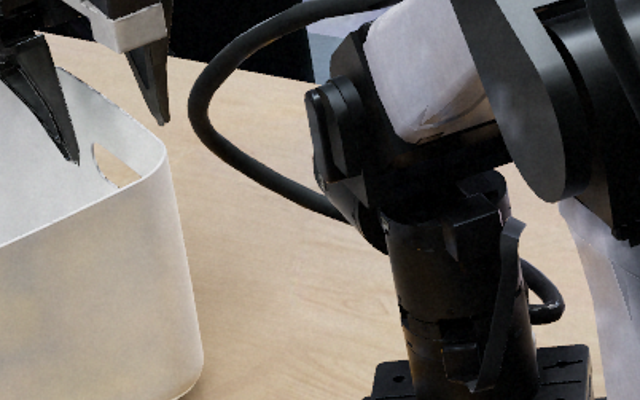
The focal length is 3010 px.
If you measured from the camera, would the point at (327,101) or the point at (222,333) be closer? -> The point at (327,101).
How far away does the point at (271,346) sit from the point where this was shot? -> ~167cm.
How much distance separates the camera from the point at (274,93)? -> ~194cm.
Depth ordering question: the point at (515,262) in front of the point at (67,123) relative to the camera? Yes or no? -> Yes.
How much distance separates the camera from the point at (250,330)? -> ~169cm.
